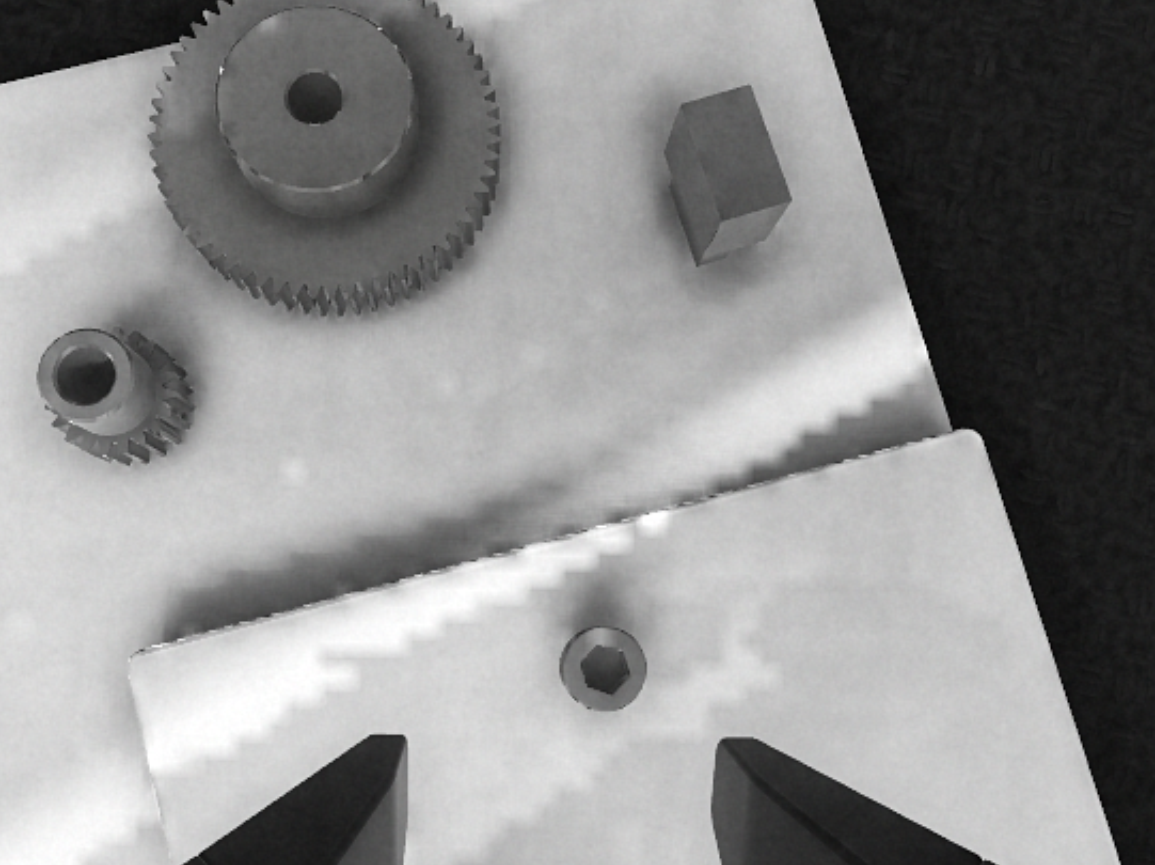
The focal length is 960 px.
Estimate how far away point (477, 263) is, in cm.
18.0
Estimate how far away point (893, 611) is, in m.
0.161
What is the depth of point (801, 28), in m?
0.187
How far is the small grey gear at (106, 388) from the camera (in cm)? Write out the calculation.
Real size ≈ 2.5 cm
Opposite edges: (45, 353), (174, 427)
Size in the image = sqrt((174 - 45)^2 + (427 - 353)^2) = 149 px
Distance from the camera = focal length * real size / size in the image = 960 * 2.5 / 149 = 16.1 cm
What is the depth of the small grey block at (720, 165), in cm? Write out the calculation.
Real size ≈ 2.6 cm
Opposite edges: (698, 98), (747, 245)
Size in the image = sqrt((747 - 698)^2 + (245 - 98)^2) = 155 px
Distance from the camera = focal length * real size / size in the image = 960 * 2.6 / 155 = 16.1 cm
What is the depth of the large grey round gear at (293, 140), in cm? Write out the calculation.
Real size ≈ 6.2 cm
Opposite edges: (149, 140), (499, 140)
Size in the image = 499 - 149 = 350 px
Distance from the camera = focal length * real size / size in the image = 960 * 6.2 / 350 = 17.0 cm
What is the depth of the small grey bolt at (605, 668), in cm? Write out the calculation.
Real size ≈ 1.3 cm
Opposite edges: (559, 668), (646, 668)
Size in the image = 646 - 559 = 87 px
Distance from the camera = focal length * real size / size in the image = 960 * 1.3 / 87 = 14.3 cm
